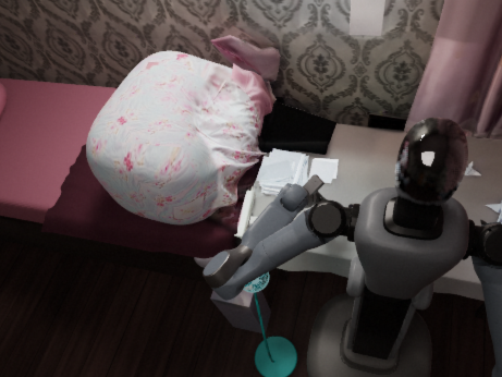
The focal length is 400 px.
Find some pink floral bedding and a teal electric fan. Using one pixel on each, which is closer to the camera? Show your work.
Pink floral bedding: pixel (168, 154), depth ~ 141.0 cm
Teal electric fan: pixel (278, 366), depth ~ 207.0 cm
Compare the depths: 141.0 < 207.0
Answer: pink floral bedding
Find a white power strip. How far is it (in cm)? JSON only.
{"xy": [248, 197], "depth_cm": 170.4}
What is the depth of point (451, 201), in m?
0.968
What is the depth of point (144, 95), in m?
1.516
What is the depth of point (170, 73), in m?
1.580
